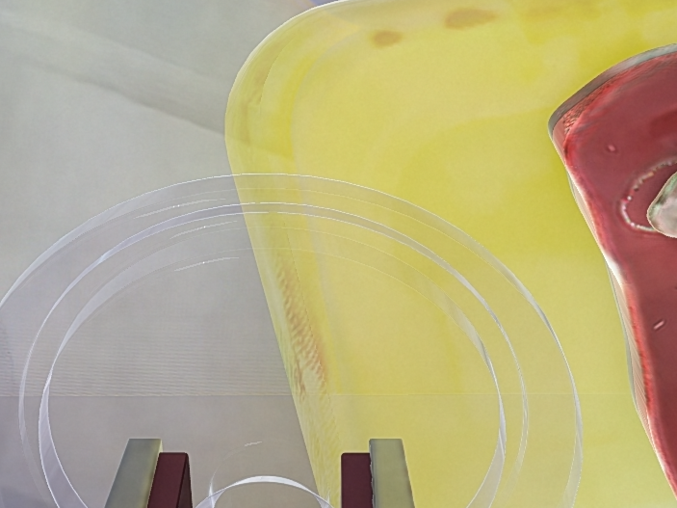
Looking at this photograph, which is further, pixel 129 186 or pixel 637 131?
pixel 129 186

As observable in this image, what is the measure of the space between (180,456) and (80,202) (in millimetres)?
73

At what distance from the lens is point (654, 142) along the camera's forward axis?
14.4 cm

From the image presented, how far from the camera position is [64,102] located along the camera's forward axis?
0.529ft

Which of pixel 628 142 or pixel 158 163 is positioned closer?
pixel 628 142

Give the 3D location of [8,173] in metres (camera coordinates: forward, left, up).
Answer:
(0.167, 0.054, 0.013)

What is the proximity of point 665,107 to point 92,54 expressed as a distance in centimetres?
8.6

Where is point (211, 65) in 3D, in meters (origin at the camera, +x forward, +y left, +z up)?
(0.159, 0.020, 0.029)

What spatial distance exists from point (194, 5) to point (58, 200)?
4.0cm

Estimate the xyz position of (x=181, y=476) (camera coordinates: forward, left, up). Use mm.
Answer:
(106, 16, -23)

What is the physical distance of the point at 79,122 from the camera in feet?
0.534

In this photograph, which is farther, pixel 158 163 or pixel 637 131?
pixel 158 163

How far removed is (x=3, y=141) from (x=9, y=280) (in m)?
0.026

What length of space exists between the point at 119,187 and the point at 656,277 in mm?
85

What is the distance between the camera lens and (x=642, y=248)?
147 mm

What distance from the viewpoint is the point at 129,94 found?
0.161 m

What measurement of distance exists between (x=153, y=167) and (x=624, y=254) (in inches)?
2.94

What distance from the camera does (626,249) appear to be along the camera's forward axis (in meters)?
0.147

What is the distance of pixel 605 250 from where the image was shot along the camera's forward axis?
0.148 metres

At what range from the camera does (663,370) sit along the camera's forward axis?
0.166 metres

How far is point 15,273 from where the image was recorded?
0.575 feet
